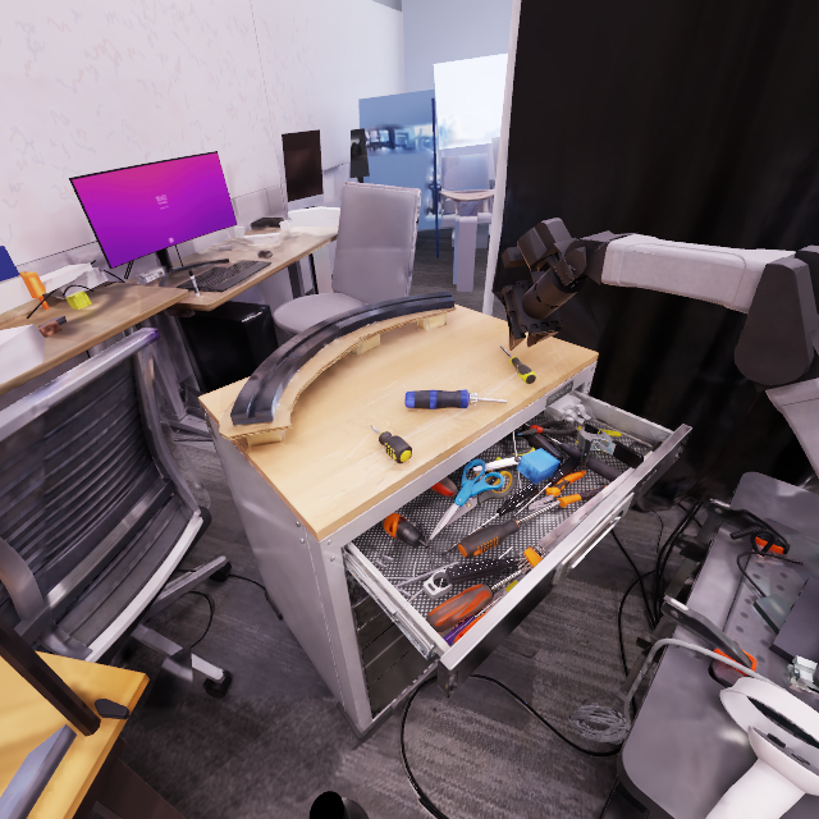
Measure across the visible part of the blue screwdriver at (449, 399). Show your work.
Real span ≈ 18.3 cm
Edge pixels: (404, 399), (506, 399)
Apparent span = 506 - 404 = 102 px
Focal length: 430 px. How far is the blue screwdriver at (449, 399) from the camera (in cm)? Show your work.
Distance from the camera = focal length · real span / apparent span = 430 · 18.3 / 102 = 77.1 cm
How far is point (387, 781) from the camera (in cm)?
105.2
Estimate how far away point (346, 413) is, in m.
0.80
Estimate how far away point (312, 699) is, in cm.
120.9
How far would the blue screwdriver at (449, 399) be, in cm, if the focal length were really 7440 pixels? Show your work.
Distance from the camera = focal length · real span / apparent span = 7440 · 18.3 / 102 = 1334.8 cm
